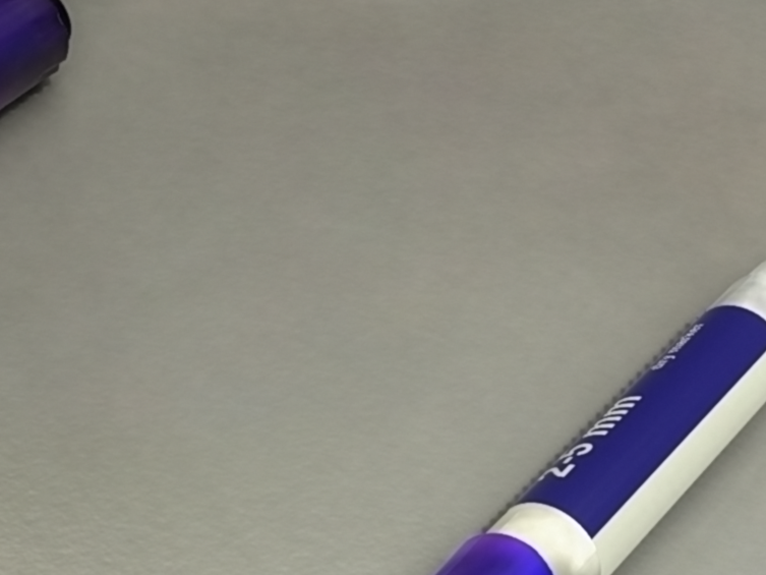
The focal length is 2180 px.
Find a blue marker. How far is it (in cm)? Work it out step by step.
Position in the image: (734, 364)
Edge pixels: (621, 396), (702, 471)
Span in the image = √((702 - 621)² + (471 - 396)²) = 110 px
Actual span ≈ 1.8 cm
Depth = focal length × actual span / span in the image = 2180 × 1.8 / 110 = 35.7 cm
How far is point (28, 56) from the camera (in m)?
0.378
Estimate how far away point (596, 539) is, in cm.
32.0
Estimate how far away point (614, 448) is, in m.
0.332
